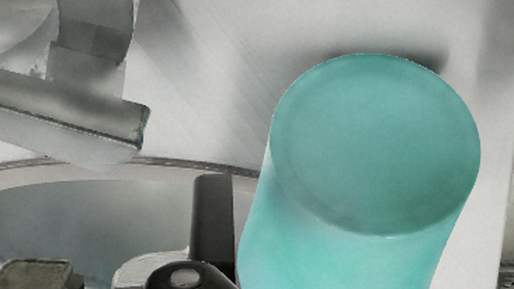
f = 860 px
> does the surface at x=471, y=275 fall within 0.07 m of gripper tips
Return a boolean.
false
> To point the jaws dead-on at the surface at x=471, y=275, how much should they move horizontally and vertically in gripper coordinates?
right: 0.062 m, down: 0.084 m
